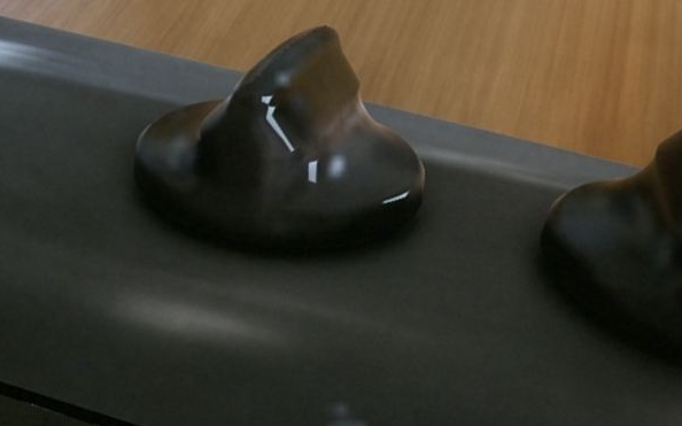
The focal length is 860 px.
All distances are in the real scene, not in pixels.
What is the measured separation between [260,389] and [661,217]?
69 millimetres

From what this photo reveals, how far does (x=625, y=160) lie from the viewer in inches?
53.19

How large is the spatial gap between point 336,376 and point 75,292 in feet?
0.132

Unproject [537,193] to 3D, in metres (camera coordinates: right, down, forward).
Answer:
(0.040, -0.004, 0.174)

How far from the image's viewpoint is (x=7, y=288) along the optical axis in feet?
0.408

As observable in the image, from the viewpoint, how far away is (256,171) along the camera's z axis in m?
0.134

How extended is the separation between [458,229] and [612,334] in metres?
0.034

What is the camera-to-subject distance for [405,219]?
150 mm

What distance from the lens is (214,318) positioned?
0.405 feet

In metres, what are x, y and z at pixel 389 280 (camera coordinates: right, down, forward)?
(0.008, 0.011, 0.136)

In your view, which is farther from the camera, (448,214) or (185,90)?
(185,90)

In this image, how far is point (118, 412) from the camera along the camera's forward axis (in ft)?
0.360

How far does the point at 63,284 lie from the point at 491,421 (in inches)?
2.51

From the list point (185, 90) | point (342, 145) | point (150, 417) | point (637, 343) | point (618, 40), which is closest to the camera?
point (150, 417)

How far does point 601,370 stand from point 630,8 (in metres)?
1.617

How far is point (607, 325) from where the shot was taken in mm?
133

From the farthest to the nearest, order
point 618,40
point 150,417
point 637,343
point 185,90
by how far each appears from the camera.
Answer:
point 618,40 → point 185,90 → point 637,343 → point 150,417

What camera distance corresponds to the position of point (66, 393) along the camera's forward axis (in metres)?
0.111

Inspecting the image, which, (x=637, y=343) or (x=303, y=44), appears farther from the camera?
(x=303, y=44)

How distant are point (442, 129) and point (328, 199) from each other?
0.074 m

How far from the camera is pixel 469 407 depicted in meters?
0.114

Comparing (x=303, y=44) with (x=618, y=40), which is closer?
(x=303, y=44)

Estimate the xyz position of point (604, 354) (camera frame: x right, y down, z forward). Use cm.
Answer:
(3.8, 2.0, 12.6)
